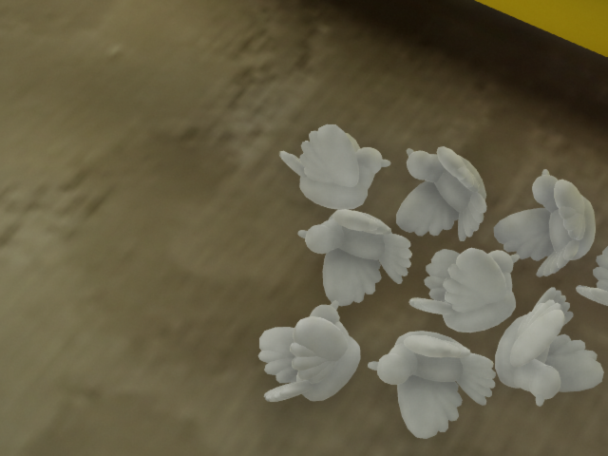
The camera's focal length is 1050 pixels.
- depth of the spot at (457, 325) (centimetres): 29.2
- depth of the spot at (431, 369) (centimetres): 28.4
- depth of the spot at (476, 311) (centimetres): 29.0
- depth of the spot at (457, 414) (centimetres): 28.3
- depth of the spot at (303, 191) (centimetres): 32.0
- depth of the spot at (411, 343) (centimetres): 27.4
